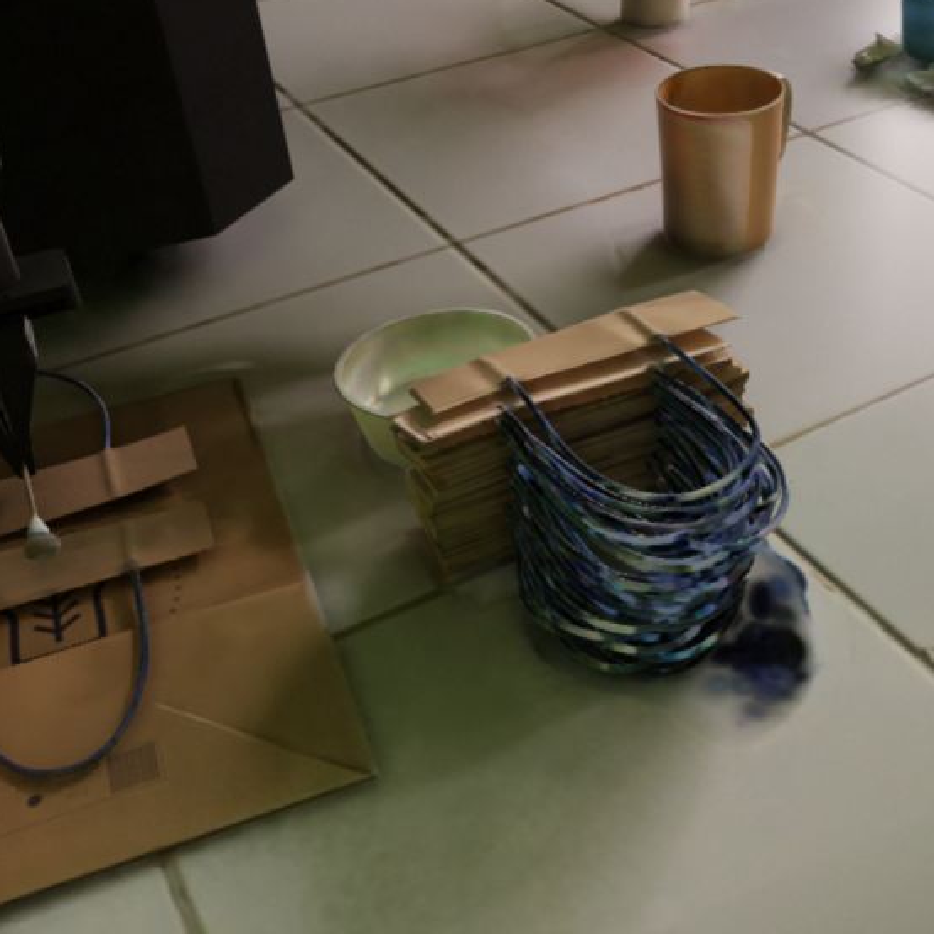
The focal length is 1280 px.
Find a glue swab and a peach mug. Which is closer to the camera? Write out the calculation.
Glue swab: at (42, 545), depth: about 59.3 cm
Peach mug: at (710, 191), depth: about 81.3 cm
Compare the depths: 59.3 < 81.3
Answer: glue swab
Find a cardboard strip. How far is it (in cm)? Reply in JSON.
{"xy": [162, 449], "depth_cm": 68.3}
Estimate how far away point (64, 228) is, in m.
0.777
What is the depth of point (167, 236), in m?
0.804
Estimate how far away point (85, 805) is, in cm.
50.5
